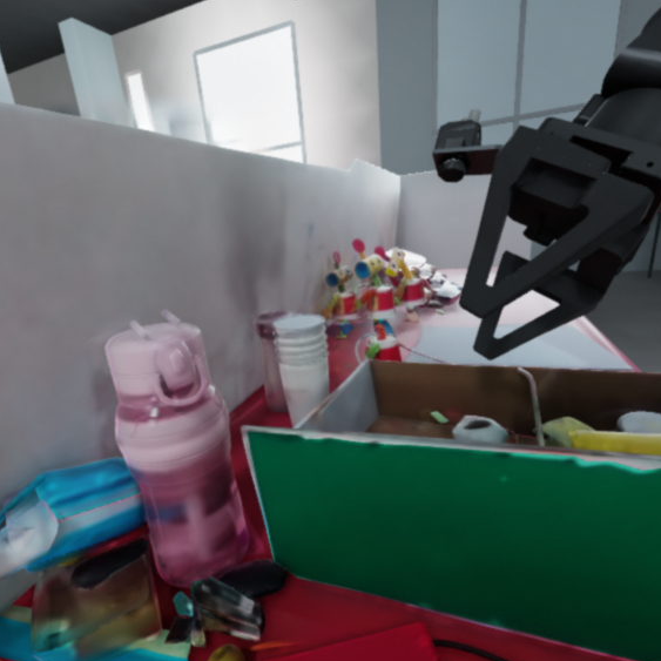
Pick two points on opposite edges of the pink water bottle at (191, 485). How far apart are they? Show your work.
True span ≈ 7.9 cm
Edge pixels: (143, 497), (234, 476)
Span in pixels = √((234 - 143)² + (497 - 476)²) = 93 px
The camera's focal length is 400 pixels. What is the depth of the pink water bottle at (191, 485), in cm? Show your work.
Distance = focal length · true span / span in pixels = 400 · 7.9 / 93 = 34.0 cm
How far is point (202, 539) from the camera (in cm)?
34.6
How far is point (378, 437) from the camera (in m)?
0.28
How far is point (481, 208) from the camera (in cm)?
183.6
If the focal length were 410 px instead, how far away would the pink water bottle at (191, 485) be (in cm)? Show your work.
Distance = focal length · true span / span in pixels = 410 · 7.9 / 93 = 34.8 cm
